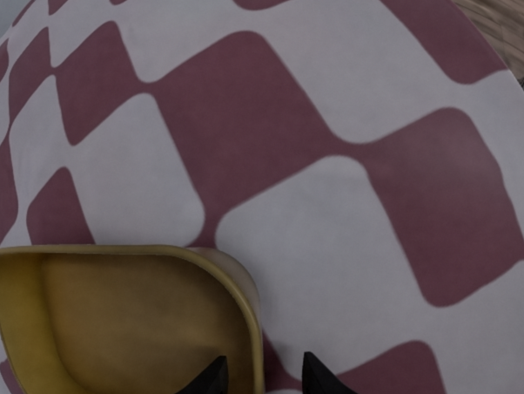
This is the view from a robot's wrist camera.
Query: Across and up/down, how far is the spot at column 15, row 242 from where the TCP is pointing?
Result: Approximately 20.7 cm left and 2.8 cm up.
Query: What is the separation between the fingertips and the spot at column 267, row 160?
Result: 8.7 cm away.
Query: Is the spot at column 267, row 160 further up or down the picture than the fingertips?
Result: The spot at column 267, row 160 is further up in the picture.
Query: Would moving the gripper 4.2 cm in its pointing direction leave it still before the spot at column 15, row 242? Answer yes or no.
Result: Yes.
